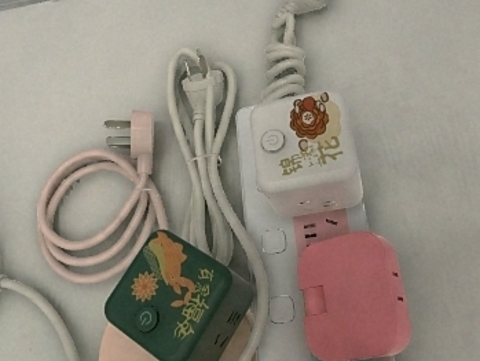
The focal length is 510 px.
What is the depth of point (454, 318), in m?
0.311
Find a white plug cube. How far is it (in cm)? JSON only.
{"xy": [310, 179], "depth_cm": 27.7}
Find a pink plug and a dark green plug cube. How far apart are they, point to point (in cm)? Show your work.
Pink plug: pixel (358, 309), depth ≈ 27.1 cm
Dark green plug cube: pixel (179, 301), depth ≈ 26.6 cm
Gap in the image plane ≈ 9.5 cm
Depth gap = 27.1 − 26.6 = 0.5 cm
Total distance = √(gap in the image plane² + depth gap²) = √(9.5² + 0.5²) = 9.5 cm
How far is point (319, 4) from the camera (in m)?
0.418
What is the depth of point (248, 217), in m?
0.338
